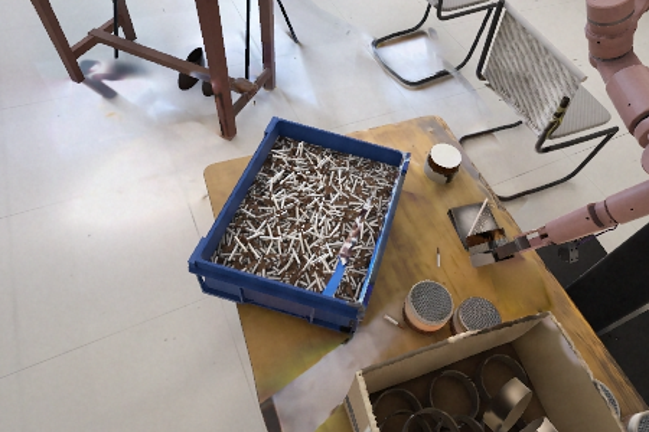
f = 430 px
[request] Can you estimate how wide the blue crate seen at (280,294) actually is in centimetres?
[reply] About 30 centimetres.
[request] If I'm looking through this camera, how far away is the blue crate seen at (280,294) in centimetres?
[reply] Roughly 70 centimetres from the viewpoint.
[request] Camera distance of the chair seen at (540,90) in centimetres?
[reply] It's roughly 154 centimetres from the lens.
